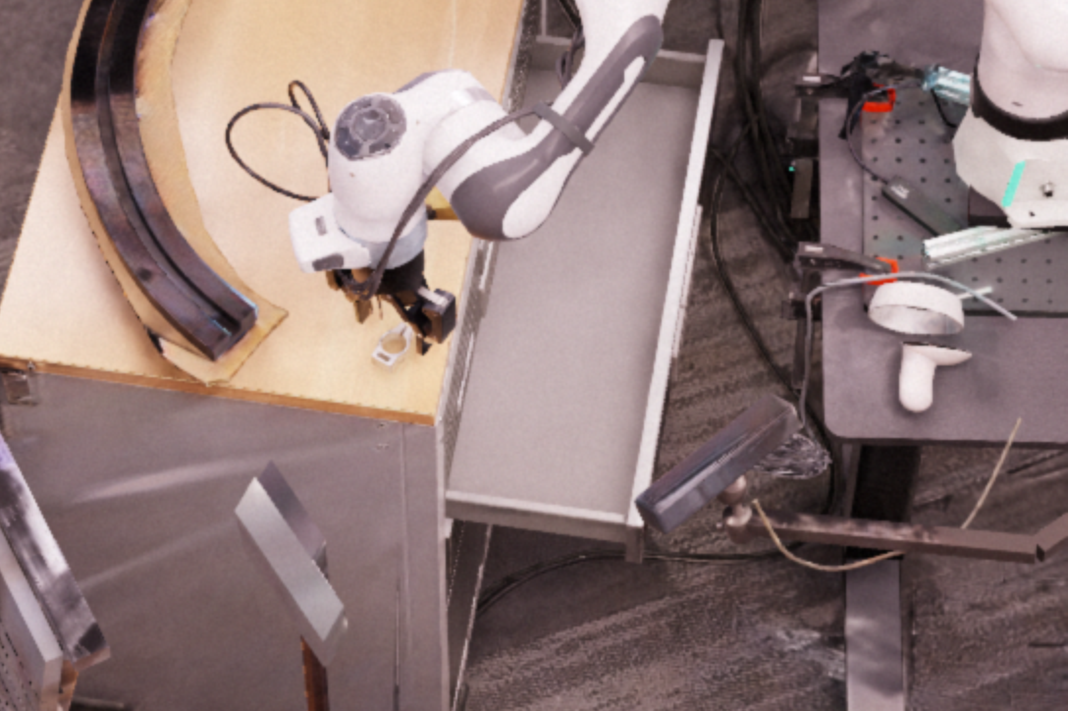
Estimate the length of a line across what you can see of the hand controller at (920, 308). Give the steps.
Physical size ≈ 9.3 cm
Edges: (869, 304), (961, 312)
Apparent size = sqrt((961 - 869)^2 + (312 - 304)^2) = 92 px
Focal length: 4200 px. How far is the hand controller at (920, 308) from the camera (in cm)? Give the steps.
Distance from the camera = focal length * physical size / apparent size = 4200 * 9.3 / 92 = 424.6 cm
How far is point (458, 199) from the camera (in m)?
3.897
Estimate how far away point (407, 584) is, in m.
4.427
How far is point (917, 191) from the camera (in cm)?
441.6
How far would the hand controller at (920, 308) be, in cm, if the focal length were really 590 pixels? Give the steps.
Distance from the camera = focal length * physical size / apparent size = 590 * 9.3 / 92 = 59.6 cm
